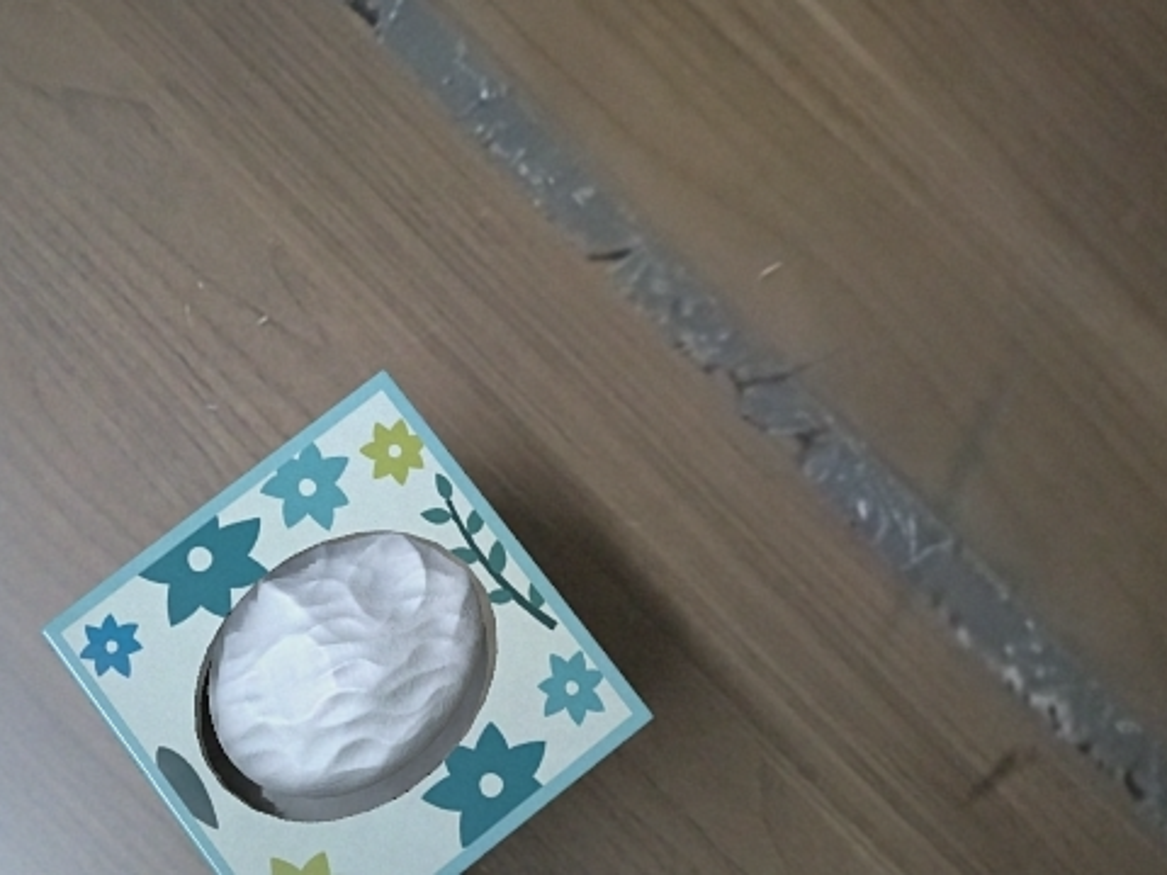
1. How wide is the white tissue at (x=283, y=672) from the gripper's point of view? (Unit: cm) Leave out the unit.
7.4
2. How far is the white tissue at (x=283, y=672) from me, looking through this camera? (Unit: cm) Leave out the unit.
62.9
